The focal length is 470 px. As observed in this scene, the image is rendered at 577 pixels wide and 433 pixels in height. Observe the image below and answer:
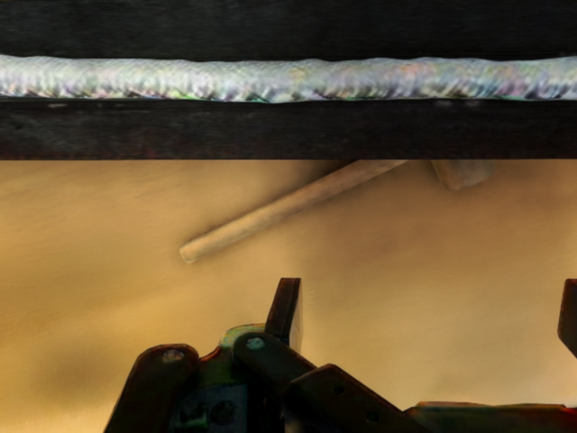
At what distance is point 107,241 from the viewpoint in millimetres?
287

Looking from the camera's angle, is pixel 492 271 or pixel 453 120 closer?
pixel 453 120

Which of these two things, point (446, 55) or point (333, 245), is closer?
point (446, 55)

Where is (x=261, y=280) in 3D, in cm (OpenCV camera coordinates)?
(-1.6, 3.9, 28.5)

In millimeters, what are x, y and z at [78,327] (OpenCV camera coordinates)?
(-134, 71, 305)

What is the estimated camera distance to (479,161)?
0.750 ft

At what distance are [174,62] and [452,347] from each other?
22.6 cm

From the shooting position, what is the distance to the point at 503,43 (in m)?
0.19

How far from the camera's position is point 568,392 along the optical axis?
287 millimetres

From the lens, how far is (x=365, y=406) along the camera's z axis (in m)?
0.08

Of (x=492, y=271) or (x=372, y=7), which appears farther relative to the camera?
(x=492, y=271)

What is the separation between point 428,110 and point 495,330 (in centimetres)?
15.8

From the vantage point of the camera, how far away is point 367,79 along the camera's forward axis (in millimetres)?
185

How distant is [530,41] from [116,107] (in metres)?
0.18

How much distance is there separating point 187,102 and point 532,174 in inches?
7.38

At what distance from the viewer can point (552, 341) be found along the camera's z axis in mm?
279

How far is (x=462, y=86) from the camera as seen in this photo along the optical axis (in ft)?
0.60
